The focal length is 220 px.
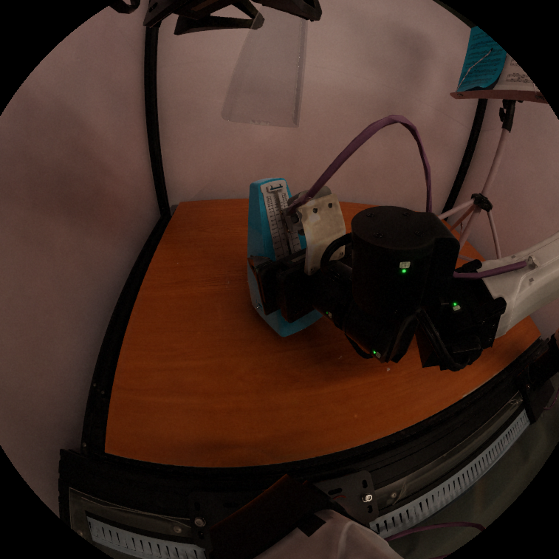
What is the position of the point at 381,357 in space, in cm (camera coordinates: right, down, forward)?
(8.2, 6.2, 15.9)

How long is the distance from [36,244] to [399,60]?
3.286 feet

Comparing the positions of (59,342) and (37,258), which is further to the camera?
(59,342)

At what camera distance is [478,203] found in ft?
1.182

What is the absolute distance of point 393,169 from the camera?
0.692 meters

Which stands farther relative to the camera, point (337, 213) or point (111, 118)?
point (111, 118)

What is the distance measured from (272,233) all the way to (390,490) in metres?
0.362

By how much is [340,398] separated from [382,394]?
6.8cm

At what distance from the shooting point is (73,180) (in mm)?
231

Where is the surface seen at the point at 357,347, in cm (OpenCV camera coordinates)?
(9.0, 7.8, 23.9)

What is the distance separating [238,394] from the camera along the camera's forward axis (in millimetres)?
262

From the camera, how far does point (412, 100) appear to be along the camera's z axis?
1.627ft

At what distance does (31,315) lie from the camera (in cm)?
15.6

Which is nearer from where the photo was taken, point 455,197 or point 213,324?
point 213,324

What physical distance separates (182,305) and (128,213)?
0.311 metres

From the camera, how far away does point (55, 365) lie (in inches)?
7.35

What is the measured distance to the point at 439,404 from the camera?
25.0cm
